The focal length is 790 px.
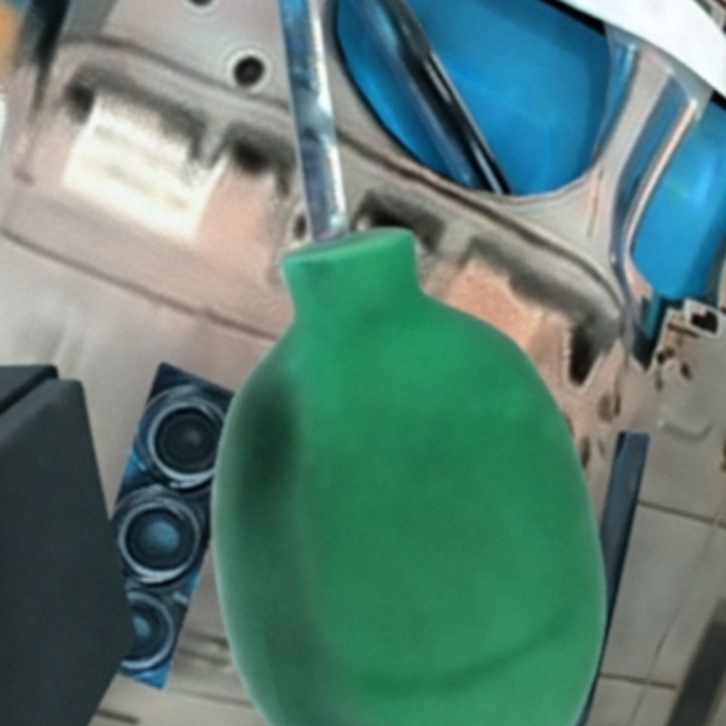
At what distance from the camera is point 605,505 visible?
0.514 ft

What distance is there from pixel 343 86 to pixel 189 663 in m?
0.100

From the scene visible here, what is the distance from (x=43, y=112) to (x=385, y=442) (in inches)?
2.89

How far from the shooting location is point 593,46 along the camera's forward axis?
157 millimetres

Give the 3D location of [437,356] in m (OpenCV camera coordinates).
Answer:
(0.009, -0.001, 0.090)

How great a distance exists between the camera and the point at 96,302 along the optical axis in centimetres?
12.3

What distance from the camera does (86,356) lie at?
0.121 m

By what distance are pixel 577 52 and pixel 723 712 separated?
0.175 meters

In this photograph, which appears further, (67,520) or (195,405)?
(195,405)

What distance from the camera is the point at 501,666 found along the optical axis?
86 millimetres

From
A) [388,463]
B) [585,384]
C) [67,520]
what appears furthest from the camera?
[585,384]

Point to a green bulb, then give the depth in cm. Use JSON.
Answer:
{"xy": [361, 541], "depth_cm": 8.4}

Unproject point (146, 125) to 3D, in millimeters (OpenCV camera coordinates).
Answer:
(-32, -35, 110)

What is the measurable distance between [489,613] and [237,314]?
6.8 centimetres

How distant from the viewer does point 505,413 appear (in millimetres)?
89

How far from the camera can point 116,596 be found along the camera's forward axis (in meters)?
0.068

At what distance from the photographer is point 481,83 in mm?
153
